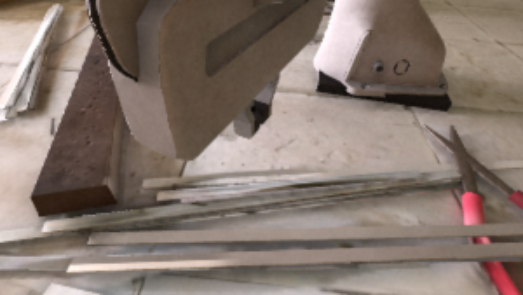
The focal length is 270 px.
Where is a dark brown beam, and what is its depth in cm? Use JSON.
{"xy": [95, 152], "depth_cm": 27.3}
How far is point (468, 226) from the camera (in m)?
0.256
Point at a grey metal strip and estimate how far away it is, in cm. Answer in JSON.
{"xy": [311, 236], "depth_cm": 24.4}
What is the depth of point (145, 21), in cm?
10.0
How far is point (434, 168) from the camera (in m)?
0.325
